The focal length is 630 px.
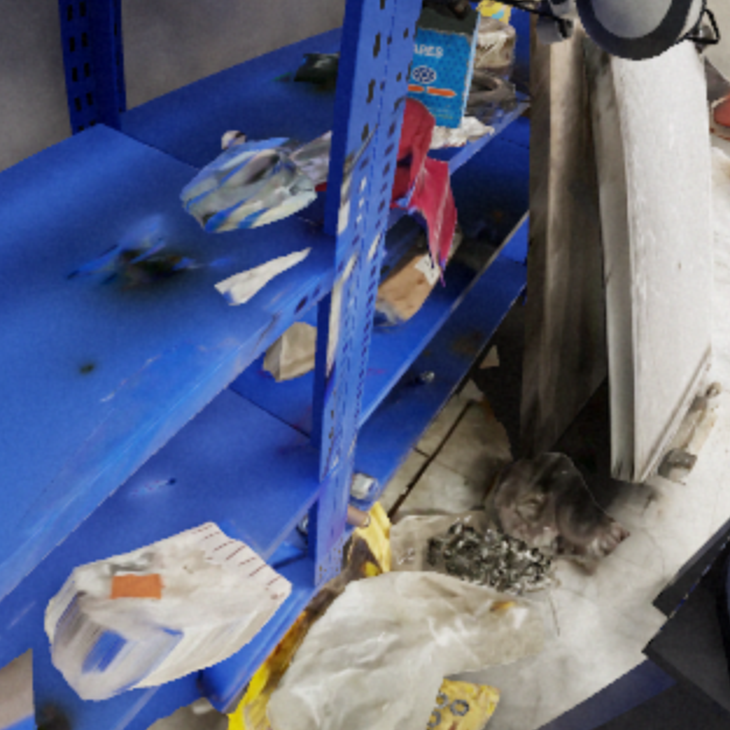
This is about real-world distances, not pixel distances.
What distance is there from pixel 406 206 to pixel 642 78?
62.6 centimetres

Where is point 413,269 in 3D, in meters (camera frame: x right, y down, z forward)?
(0.077, -0.151, 0.987)

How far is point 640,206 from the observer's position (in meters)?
0.977

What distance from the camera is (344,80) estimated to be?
0.471 meters

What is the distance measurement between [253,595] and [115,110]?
55.3cm

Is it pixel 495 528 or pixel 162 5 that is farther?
pixel 495 528

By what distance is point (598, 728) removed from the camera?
0.531 m

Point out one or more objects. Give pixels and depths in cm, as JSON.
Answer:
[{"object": "blue steel rack", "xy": [358, 141], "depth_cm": 46.8}, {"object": "translucent plastic bag", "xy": [383, 691], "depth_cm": 93.5}]

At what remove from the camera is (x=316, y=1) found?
1011 millimetres

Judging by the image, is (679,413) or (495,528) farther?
(679,413)

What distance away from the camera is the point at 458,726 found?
0.972 metres

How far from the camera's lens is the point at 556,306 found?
1146 millimetres

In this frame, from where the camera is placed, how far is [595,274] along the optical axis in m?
1.272

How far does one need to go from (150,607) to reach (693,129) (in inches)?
52.95

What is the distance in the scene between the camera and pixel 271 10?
36.60 inches

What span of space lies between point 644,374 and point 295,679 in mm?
814

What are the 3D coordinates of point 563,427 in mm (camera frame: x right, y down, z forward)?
(460, 157, 1433)

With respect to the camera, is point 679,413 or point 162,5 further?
point 679,413
